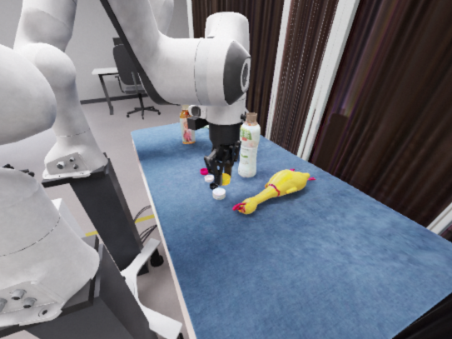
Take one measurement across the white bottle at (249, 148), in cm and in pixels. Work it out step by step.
Real size ~ 21.2 cm
Opposite edges: (248, 177), (251, 112)
Apparent size = sqrt((251 - 248)**2 + (177 - 112)**2) = 65 px
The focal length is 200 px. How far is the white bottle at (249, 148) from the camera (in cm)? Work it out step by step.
Depth = focal length * real size / apparent size = 200 * 21.2 / 65 = 65.2 cm
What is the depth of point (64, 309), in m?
0.355
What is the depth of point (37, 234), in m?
0.301
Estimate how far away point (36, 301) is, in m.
0.347
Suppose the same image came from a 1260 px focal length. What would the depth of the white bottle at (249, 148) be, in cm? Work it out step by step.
Depth = focal length * real size / apparent size = 1260 * 21.2 / 65 = 411.0 cm
